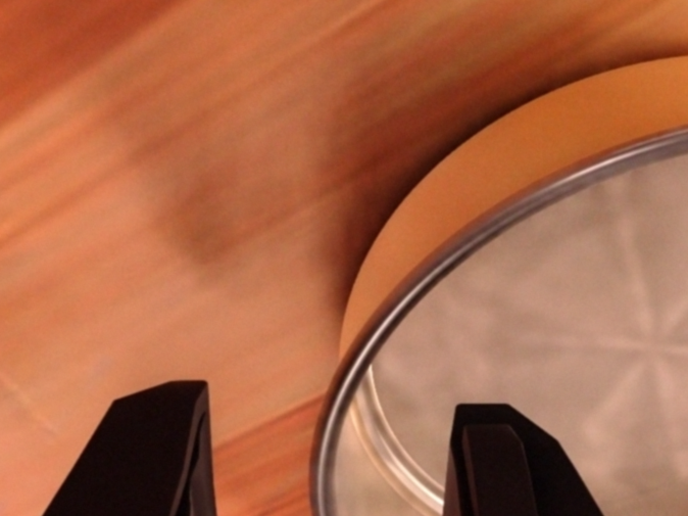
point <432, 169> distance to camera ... 12 centimeters
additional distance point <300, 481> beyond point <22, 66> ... 4 centimeters
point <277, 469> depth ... 15 centimeters
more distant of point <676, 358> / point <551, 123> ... point <676, 358>
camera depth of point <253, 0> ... 11 centimeters
